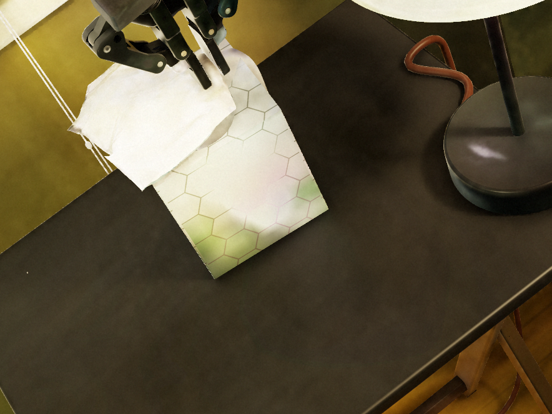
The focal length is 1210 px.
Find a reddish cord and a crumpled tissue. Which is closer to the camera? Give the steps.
Reddish cord: pixel (423, 70), depth: about 103.9 cm
Crumpled tissue: pixel (122, 117), depth: about 92.6 cm
Depths: 92.6 < 103.9
Closer: crumpled tissue
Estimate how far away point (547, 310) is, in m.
1.628
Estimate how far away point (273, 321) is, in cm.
94.7
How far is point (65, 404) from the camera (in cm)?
97.1
